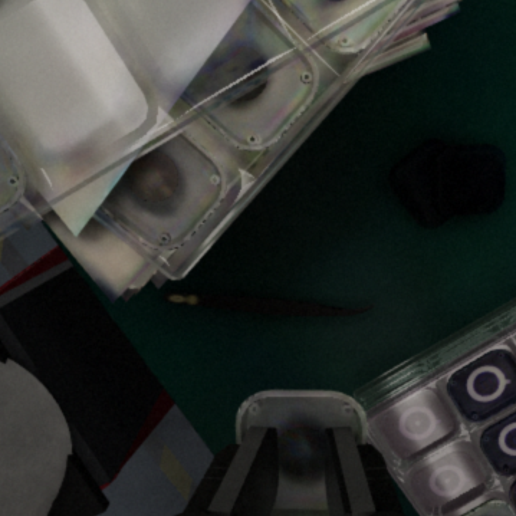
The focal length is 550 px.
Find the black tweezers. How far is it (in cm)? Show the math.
Location: (235, 302)
Opposite edges: (164, 299), (366, 311)
Apparent span = √((366 - 164)² + (311 - 299)²) = 202 px
True span ≈ 12.8 cm
Distance from the camera = focal length × true span / apparent span = 550 × 12.8 / 202 = 34.9 cm
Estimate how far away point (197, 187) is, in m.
0.173
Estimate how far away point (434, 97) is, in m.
0.322
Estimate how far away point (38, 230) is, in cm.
105.0
